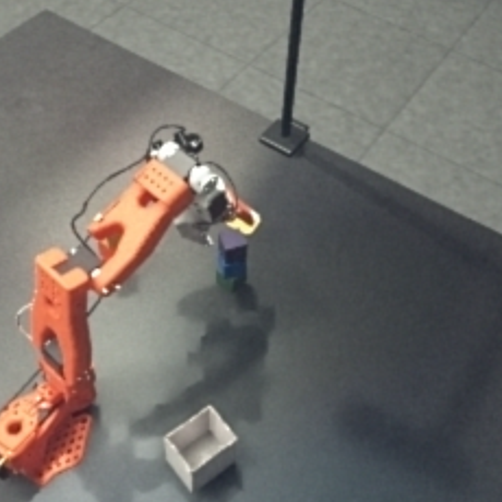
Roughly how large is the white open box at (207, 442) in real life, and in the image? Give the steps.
True size ≈ 7.1 cm
Opposite edges: (173, 469), (228, 427)
Size in pixels = √((228 - 173)² + (469 - 427)²) = 69 px
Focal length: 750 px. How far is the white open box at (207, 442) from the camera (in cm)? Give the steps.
Depth = focal length × true size / size in pixels = 750 × 7.1 / 69 = 77.2 cm
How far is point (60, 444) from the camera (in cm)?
81.1
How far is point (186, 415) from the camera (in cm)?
85.1
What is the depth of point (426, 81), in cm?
244.9
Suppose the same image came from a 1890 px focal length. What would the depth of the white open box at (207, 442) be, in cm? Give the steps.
Depth = focal length × true size / size in pixels = 1890 × 7.1 / 69 = 194.5 cm
